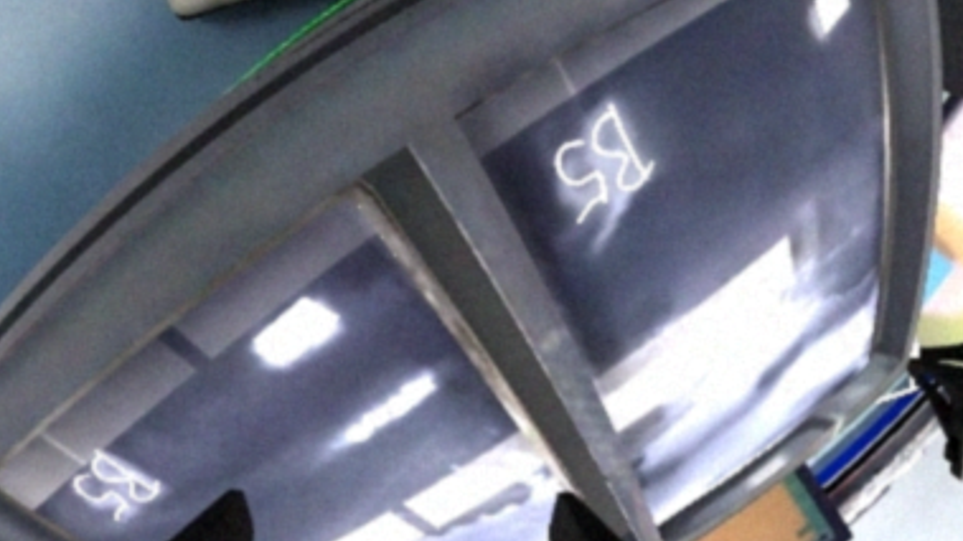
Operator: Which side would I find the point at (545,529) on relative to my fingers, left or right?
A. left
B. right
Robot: B. right
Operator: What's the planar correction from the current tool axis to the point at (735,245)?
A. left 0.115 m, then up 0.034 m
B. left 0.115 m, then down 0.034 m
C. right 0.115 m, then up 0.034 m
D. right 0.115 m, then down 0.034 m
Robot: C. right 0.115 m, then up 0.034 m
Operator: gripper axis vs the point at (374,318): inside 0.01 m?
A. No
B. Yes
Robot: A. No
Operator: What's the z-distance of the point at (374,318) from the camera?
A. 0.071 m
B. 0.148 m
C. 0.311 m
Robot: B. 0.148 m
